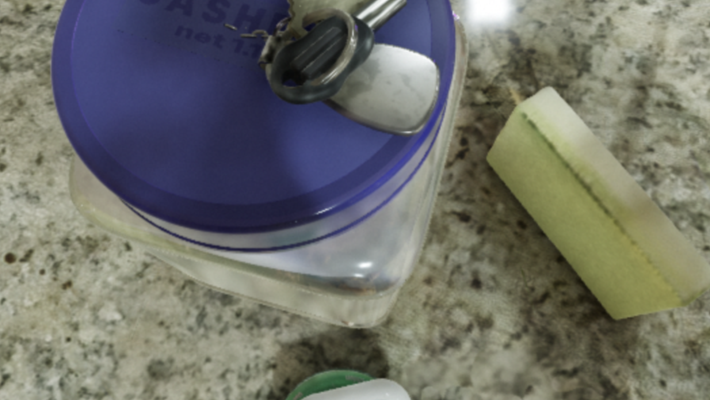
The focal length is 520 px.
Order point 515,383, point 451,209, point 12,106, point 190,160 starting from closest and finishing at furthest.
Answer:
point 190,160
point 515,383
point 451,209
point 12,106

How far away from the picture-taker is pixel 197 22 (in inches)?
5.79

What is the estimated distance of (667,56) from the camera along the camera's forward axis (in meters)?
0.34

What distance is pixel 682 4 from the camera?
0.35m

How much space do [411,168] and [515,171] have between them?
0.540 feet

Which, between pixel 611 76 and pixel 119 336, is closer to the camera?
pixel 119 336

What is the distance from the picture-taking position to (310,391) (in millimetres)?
263

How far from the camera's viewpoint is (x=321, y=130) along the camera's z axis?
0.14 m

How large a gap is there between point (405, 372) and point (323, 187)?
0.18 meters

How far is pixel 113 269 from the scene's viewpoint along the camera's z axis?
11.82 inches

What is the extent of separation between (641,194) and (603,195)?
0.02 metres

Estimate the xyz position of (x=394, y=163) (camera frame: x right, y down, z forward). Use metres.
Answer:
(0.010, -0.009, 0.134)

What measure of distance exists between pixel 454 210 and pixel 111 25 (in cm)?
21.4

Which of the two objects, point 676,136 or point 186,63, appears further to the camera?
point 676,136

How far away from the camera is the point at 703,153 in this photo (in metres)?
0.32

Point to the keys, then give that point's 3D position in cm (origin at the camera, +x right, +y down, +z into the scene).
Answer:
[348,49], at (-0.1, -3.6, 12.5)

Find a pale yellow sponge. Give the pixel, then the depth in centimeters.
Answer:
(553, 175), 26.1 centimeters

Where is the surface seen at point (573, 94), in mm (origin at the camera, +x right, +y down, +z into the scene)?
(136, -66, 334)

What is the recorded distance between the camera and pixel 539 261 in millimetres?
301
